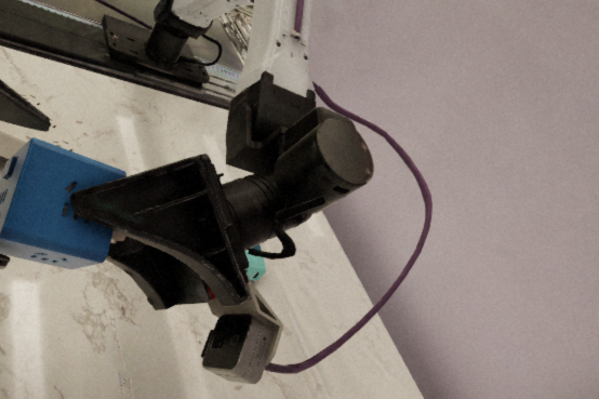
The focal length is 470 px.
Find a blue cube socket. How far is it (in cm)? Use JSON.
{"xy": [24, 188], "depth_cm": 25.7}
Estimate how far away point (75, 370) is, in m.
0.423
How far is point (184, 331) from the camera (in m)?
0.513
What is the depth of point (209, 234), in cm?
31.5
